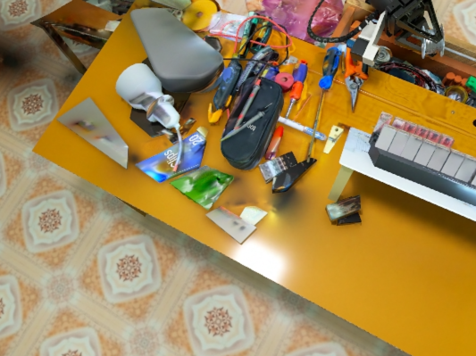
(1) Give the true size of the dark grey container at pixel (186,72) along its longest axis. Report lengths in metres.
Solution: 0.242 m
(2) Edge to edge, how wide is the dark grey container at pixel (186,72) (metres)?
Solution: 0.128 m
(3) What's the spatial distance between the black tool pouch at pixel (257,136) and the dark grey container at pixel (186,72) (metres)?
Solution: 0.211 m
(4) From the white relay panel at pixel (426,170), how far is the grey sheet at pixel (105,140) (metres)?
Solution: 0.663 m
